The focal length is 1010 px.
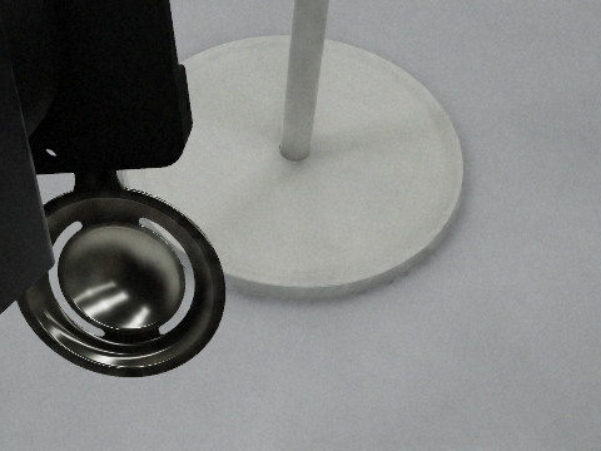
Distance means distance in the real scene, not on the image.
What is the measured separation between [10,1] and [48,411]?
0.363 m

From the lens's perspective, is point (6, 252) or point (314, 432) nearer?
point (6, 252)

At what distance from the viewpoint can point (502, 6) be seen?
2.446ft

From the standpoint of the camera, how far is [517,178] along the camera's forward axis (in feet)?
2.101

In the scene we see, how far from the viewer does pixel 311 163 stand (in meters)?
0.622

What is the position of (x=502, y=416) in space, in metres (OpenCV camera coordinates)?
(0.106, 0.100, 0.534)

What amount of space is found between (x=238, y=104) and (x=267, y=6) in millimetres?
113

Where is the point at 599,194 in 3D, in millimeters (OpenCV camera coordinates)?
(186, -19, 637)

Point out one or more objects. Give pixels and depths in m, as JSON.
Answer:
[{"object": "kitchen utensil", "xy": [132, 264], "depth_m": 0.353}]

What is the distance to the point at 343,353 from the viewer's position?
1.807 feet

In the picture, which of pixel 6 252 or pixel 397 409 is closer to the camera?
pixel 6 252

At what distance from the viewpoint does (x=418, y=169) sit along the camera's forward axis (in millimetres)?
625

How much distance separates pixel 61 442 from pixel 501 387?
0.231 m

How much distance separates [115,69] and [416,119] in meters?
0.453

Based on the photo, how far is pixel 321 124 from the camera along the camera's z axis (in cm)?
64.3

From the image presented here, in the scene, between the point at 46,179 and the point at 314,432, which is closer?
the point at 314,432

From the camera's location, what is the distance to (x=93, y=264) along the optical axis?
1.153ft

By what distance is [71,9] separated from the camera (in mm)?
208
